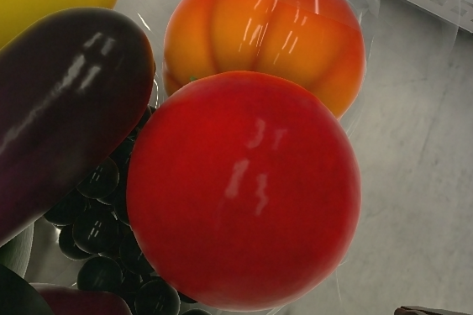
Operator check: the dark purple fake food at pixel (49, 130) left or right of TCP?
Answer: left
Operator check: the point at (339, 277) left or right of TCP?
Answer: right
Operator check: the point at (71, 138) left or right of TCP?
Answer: left
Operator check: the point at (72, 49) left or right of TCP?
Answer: left
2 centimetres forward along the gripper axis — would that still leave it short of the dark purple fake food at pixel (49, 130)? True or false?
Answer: true
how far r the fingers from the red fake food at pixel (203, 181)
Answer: 3.8 centimetres
